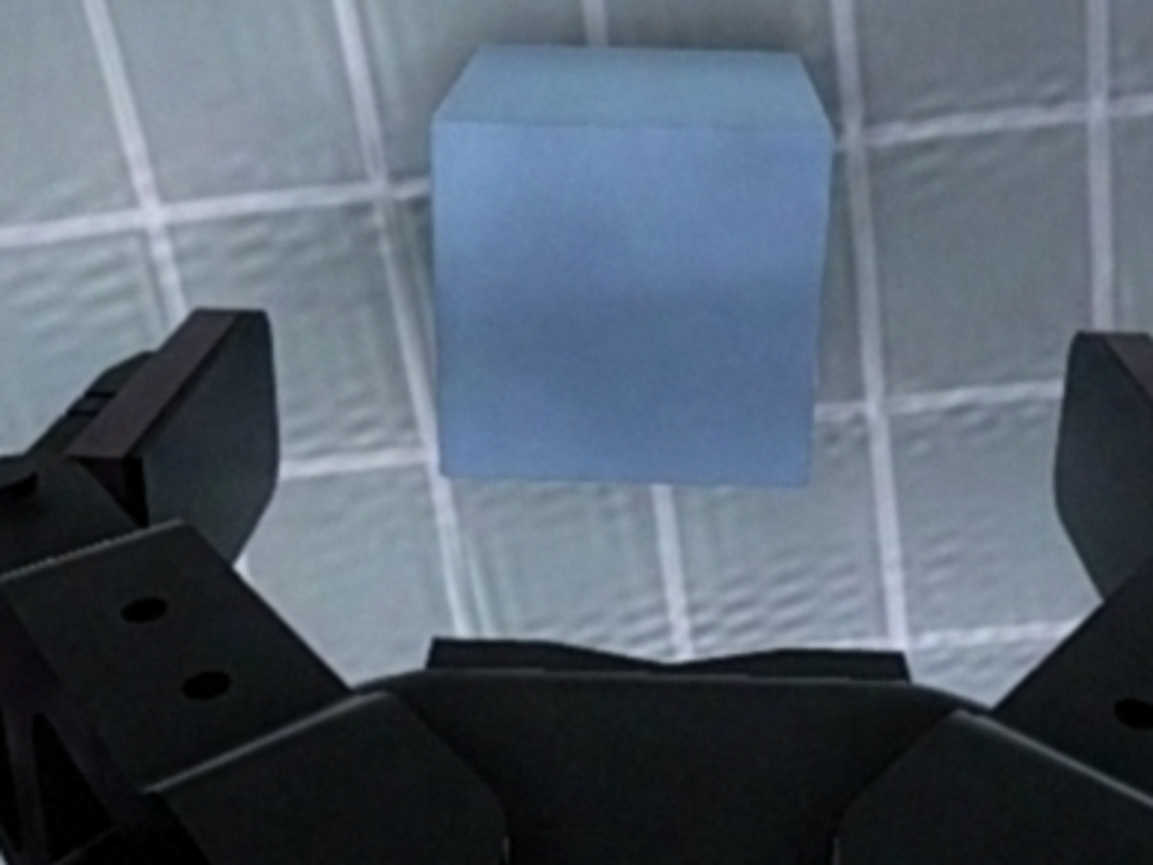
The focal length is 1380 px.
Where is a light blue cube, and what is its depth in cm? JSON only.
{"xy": [690, 263], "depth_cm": 17.9}
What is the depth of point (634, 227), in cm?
17.7
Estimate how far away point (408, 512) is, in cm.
25.0
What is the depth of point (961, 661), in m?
0.259
